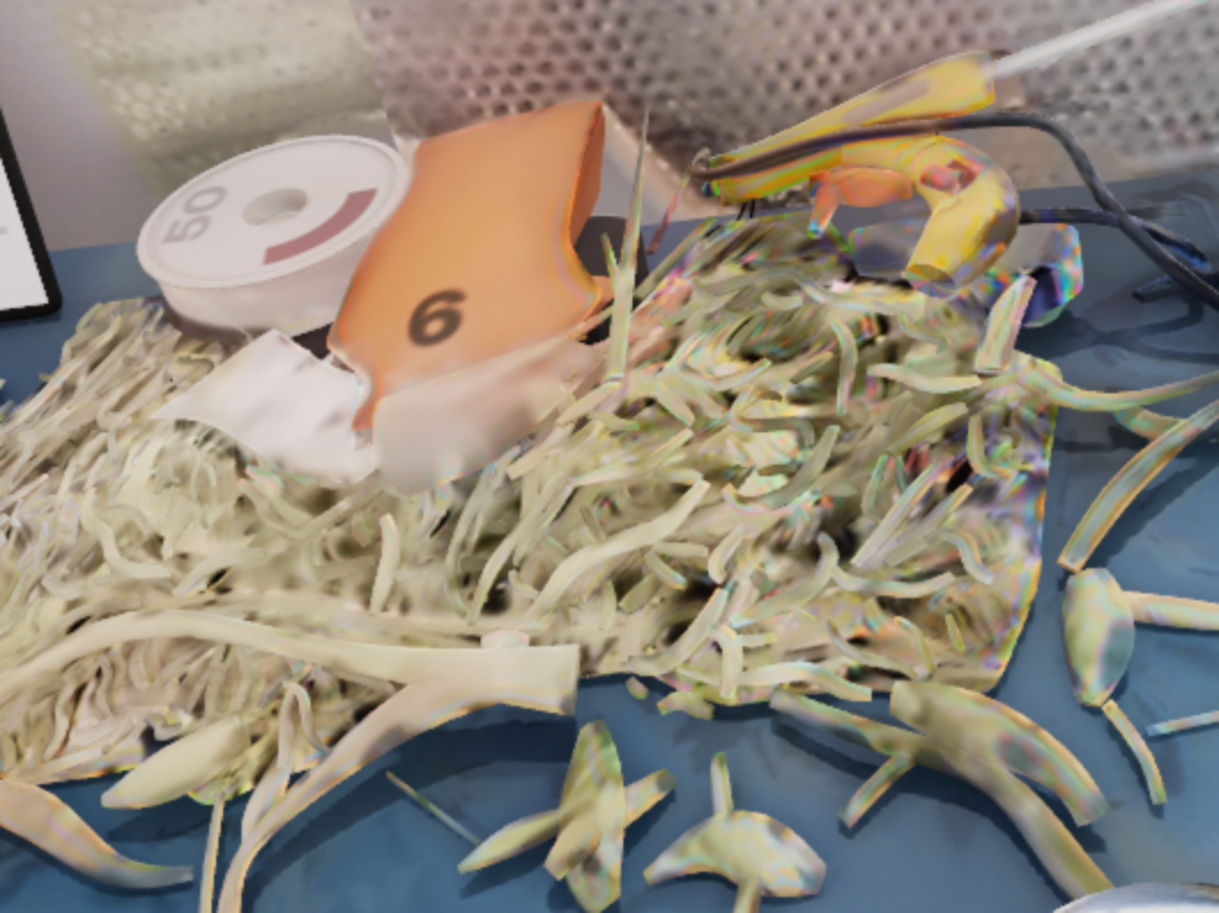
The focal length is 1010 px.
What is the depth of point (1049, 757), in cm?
24.7
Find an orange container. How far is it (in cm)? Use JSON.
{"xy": [470, 382], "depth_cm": 32.4}
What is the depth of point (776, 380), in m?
0.349
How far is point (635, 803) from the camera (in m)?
0.260
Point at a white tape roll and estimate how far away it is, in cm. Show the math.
Pixel: (210, 263)
Opposite edges: (158, 281), (386, 205)
Span in pixels = sqrt((386 - 158)**2 + (281 - 205)**2) = 240 px
Actual span ~ 9.1 cm
Distance from the camera = focal length * actual span / span in pixels = 1010 * 9.1 / 240 = 38.3 cm
